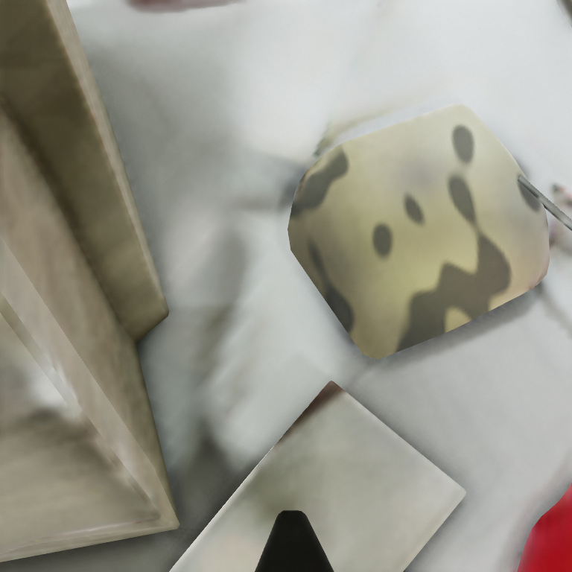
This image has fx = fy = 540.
(1) Along the hand's own axes, what displacement gets it to point <64, 310>, in centimetres?
Solution: Left by 3.8 centimetres, up by 4.4 centimetres, forward by 0.6 centimetres
(2) is point <71, 323> left of the jaws
Write 1 for yes and 0 for no.
Solution: 1
(3) Are the gripper and point <316, 165> aligned to within 4 centimetres? Write 1 for yes and 0 for no.
Solution: 0
